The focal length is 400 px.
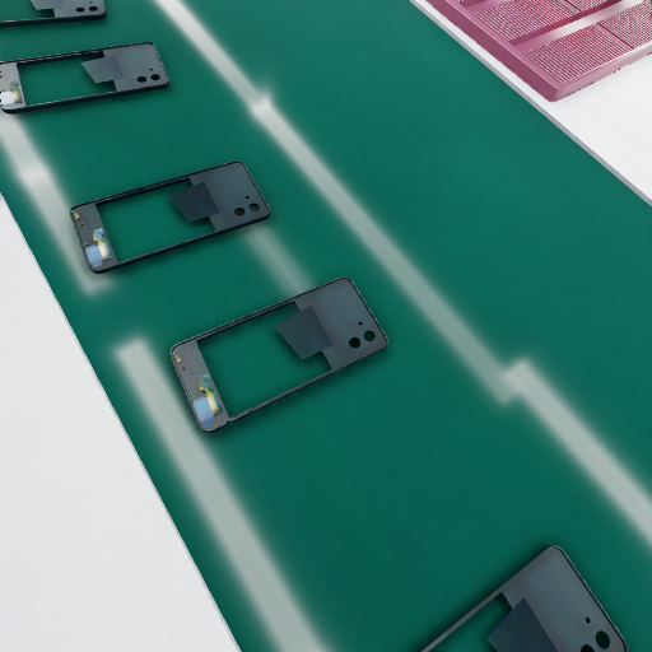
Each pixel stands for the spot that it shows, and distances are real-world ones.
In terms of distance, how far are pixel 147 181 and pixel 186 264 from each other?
10.1 cm

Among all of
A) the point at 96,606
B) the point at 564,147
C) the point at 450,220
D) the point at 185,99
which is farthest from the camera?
the point at 564,147

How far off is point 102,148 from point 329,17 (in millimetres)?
345

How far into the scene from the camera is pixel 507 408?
1.073 feet

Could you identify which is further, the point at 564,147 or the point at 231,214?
the point at 564,147

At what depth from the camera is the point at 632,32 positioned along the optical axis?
0.557 metres

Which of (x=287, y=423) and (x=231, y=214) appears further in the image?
(x=231, y=214)

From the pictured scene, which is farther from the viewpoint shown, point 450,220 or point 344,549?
point 450,220

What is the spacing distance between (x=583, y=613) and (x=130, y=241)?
439mm

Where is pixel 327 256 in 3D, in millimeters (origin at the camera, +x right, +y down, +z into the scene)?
(2, -63, 369)

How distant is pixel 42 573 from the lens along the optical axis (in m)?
0.243

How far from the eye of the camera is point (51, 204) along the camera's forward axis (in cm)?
35.8

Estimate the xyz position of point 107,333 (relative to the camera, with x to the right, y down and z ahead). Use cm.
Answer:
(-17.0, 0.5, 31.5)

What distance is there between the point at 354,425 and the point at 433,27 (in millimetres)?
547

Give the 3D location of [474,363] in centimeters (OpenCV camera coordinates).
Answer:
(12.5, 3.2, 34.0)

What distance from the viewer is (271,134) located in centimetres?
42.5

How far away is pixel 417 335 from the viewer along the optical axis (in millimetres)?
345

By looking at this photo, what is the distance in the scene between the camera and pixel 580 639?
261 millimetres

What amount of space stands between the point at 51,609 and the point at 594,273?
50.3 centimetres

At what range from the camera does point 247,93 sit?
447 millimetres

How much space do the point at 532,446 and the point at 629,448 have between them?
8.3cm

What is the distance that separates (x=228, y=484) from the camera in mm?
280

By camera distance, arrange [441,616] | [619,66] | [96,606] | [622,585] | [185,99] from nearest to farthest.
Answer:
[96,606] → [441,616] → [622,585] → [185,99] → [619,66]
